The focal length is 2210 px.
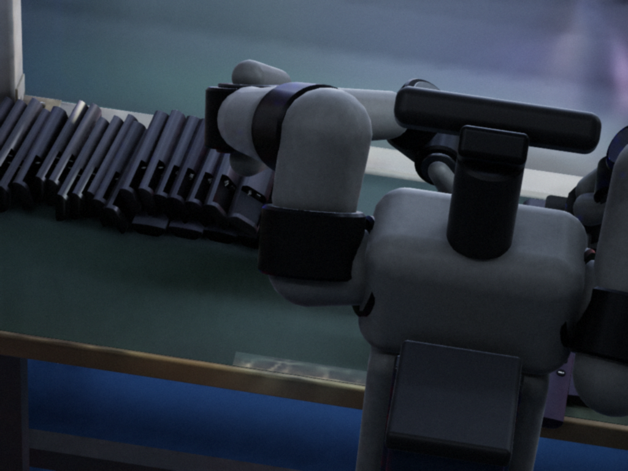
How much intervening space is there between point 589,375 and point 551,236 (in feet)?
0.427

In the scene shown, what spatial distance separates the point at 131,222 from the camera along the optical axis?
8.960 ft

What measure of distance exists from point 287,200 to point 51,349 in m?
0.649

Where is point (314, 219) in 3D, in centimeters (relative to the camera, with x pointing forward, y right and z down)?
(198.3, 0.1, -1.5)

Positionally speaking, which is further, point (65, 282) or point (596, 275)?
point (65, 282)

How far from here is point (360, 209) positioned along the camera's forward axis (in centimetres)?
278.1

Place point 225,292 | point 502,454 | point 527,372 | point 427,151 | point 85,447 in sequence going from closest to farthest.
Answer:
point 502,454 → point 527,372 → point 427,151 → point 225,292 → point 85,447

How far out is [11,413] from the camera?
10.537 ft

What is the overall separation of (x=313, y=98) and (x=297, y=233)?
0.123 m

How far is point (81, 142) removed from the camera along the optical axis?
109.76 inches

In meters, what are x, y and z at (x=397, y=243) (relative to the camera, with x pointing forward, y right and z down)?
(1.983, 0.074, 0.007)

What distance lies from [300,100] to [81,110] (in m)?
0.886

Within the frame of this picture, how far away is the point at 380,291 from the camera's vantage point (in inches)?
78.74

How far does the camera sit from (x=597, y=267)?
6.557 feet

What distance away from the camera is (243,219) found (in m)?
2.685

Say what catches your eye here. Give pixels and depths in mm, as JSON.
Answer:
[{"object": "black remote", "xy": [175, 165], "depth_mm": 2740}]

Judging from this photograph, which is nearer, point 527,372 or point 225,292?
point 527,372

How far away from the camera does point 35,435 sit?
3331 millimetres
